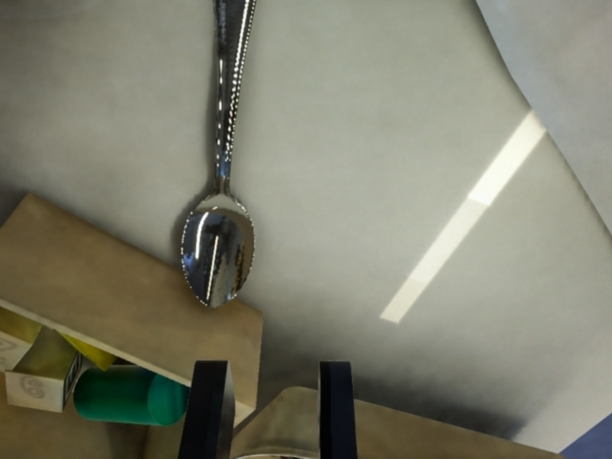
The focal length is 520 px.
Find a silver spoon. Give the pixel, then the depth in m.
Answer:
[212, 272], 0.257 m

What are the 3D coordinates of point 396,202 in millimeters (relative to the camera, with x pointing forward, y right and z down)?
(247, 43, -13)

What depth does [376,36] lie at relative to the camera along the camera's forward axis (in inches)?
7.91

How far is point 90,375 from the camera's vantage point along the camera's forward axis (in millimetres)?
283

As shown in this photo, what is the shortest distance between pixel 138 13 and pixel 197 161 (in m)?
0.065

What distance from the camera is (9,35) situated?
199 millimetres

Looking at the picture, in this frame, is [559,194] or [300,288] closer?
[559,194]

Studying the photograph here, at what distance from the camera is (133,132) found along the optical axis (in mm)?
224

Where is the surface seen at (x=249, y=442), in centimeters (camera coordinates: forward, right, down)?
(27.3, -2.9, 11.2)

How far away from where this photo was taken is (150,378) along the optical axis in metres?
0.258

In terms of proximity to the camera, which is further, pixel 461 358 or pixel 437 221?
pixel 461 358

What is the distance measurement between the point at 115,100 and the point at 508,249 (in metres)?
0.199

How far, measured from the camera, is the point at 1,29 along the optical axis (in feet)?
0.649

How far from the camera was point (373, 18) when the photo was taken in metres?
0.197

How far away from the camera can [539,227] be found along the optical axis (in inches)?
10.11

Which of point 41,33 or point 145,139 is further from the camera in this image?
point 145,139

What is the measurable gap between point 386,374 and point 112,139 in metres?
0.209

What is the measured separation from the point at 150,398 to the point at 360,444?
10.7 centimetres
